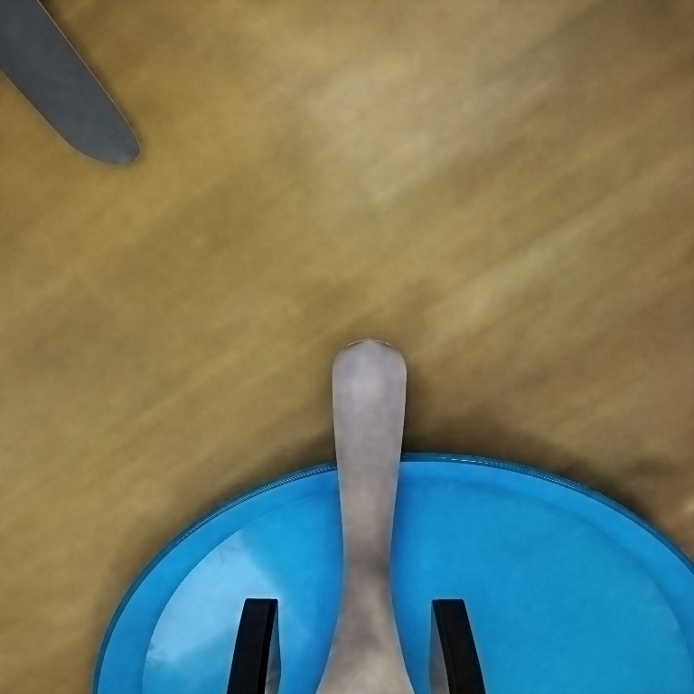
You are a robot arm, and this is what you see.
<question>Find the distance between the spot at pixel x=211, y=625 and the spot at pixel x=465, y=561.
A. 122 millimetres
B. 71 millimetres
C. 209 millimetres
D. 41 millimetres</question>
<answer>B.</answer>
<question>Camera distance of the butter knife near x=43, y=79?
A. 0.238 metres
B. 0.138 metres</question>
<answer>B.</answer>
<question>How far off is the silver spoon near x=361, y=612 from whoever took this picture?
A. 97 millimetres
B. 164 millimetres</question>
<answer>B.</answer>
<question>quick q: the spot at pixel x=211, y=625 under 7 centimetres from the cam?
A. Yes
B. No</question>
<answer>B.</answer>
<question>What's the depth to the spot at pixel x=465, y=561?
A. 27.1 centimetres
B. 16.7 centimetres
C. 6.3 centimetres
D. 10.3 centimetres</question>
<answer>B.</answer>
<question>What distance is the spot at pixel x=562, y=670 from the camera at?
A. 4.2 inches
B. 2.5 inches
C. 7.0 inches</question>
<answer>C.</answer>
